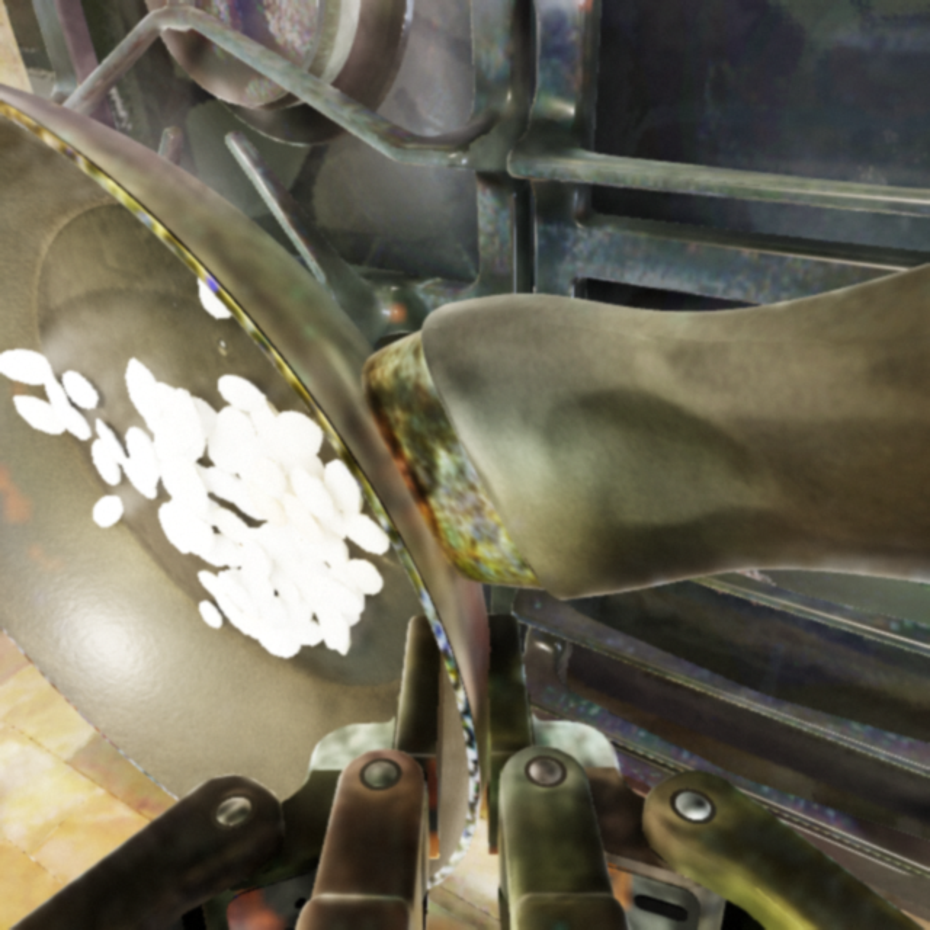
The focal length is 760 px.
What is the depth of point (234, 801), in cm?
9.8
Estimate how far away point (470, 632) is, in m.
0.12
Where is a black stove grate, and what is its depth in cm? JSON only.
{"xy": [564, 53], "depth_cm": 21.9}
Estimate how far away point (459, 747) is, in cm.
16.4
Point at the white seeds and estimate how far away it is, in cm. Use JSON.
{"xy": [286, 457], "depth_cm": 16.9}
